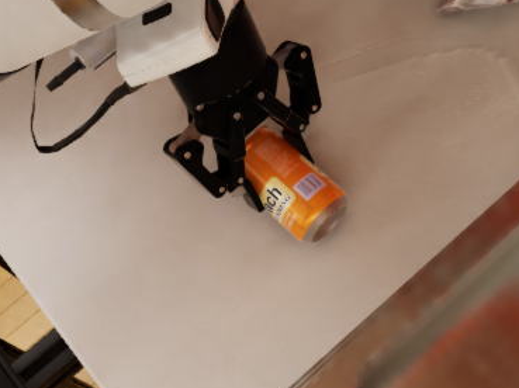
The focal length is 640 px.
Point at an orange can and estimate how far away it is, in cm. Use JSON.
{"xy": [297, 179], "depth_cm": 52.8}
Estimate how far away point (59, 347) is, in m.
0.64
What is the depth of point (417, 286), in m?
0.54
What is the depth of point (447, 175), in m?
0.57
